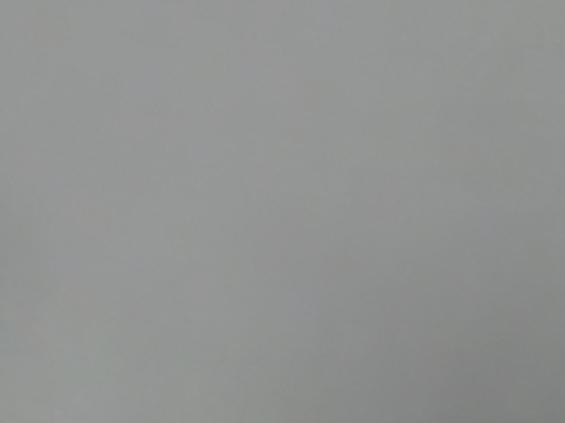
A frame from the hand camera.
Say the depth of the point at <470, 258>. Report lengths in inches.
around 12.7 inches
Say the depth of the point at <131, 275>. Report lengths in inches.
around 12.6 inches
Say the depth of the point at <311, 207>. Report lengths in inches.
around 12.6 inches
